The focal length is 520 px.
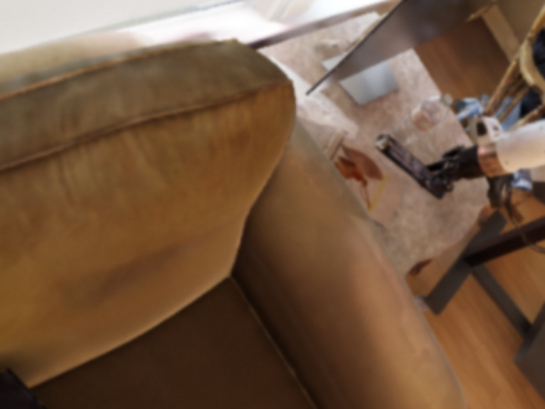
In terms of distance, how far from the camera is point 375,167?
50.58 inches

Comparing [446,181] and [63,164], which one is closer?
[63,164]

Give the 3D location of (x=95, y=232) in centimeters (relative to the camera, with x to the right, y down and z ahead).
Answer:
(-23.2, 3.8, 73.7)

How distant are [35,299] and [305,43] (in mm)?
910

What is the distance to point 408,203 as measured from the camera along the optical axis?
4.253 feet

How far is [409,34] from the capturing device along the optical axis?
44.63 inches

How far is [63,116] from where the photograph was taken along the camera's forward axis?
71.1 cm

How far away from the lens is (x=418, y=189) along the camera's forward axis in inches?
52.23

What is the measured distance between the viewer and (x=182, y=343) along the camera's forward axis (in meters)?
1.040

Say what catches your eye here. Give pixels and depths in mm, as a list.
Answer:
- monitor [366, 50]: 1040 mm
- clear plastic water bottle [421, 118]: 1245 mm

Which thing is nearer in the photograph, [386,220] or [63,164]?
[63,164]

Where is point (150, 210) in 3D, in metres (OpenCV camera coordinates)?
(-0.172, 0.009, 0.780)

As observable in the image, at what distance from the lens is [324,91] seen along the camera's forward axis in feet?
4.305

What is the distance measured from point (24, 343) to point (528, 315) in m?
1.976

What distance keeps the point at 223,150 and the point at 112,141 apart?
0.532 feet

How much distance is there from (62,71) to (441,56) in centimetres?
208.5

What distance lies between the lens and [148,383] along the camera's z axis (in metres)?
0.988

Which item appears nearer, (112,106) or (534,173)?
(112,106)
